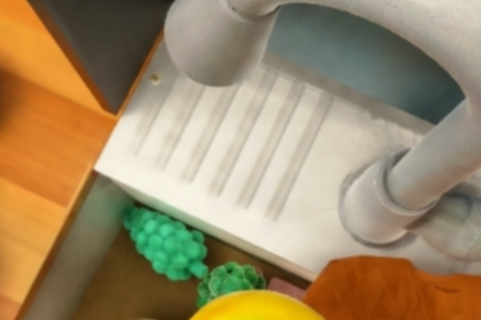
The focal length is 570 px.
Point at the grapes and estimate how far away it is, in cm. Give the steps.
Pixel: (159, 240)
Edges: (152, 266), (175, 222)
Size in the image = √((175 − 152)² + (266 − 222)²) = 50 px
Real size ≈ 3.6 cm
Depth = focal length × real size ÷ size in the image = 570 × 3.6 ÷ 50 = 41.0 cm
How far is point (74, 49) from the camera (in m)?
0.262
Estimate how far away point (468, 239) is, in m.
0.270
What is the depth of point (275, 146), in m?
0.341
